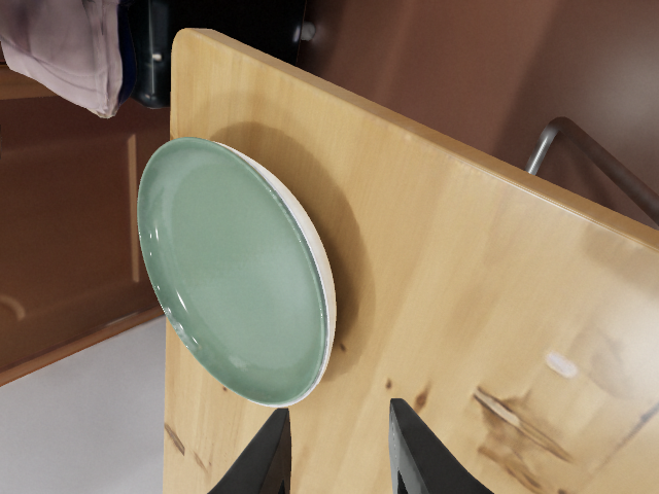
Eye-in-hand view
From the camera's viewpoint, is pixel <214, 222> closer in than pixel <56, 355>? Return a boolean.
true
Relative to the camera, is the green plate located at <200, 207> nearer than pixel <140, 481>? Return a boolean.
true
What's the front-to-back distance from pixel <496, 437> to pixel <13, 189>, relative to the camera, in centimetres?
93.4
